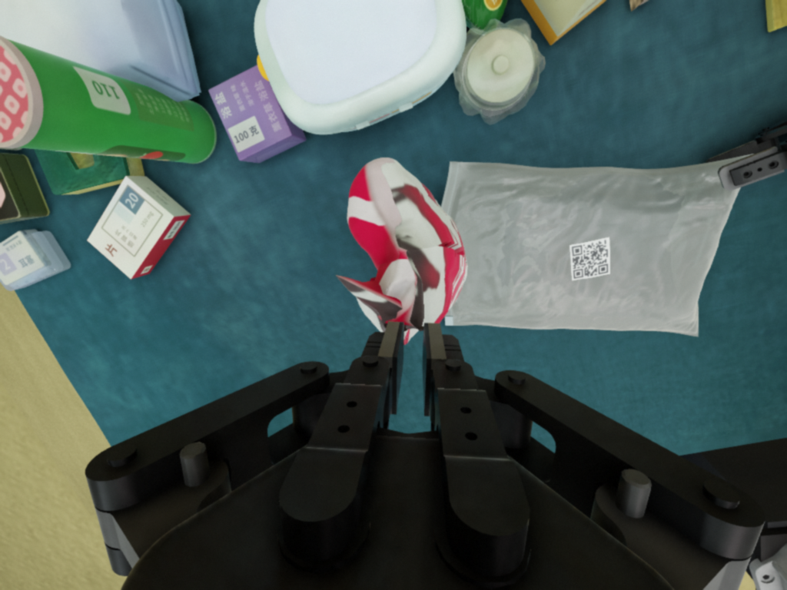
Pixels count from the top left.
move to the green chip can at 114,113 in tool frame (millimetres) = 244 to the left, 122 up, 163 forward
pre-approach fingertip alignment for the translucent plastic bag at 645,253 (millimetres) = 218 to the right, 4 up
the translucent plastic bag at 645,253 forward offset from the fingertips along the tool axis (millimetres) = 223
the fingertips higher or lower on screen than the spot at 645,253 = lower
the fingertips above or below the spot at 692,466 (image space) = above
